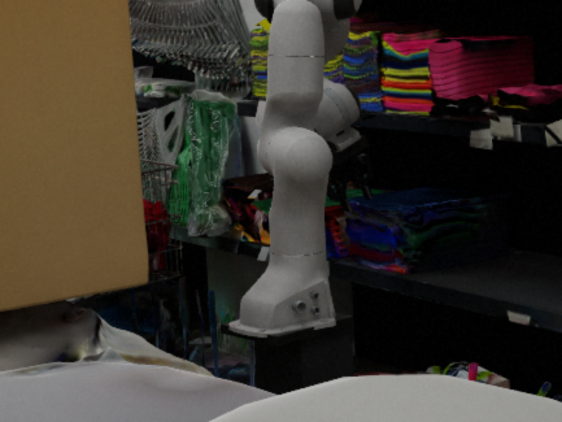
the pink cloth at (526, 96) camera range ... 299 cm
farther target (the point at (86, 135), the folded blue cloth at (423, 203)) ... the folded blue cloth at (423, 203)
camera range to the point at (113, 321) ... 455 cm
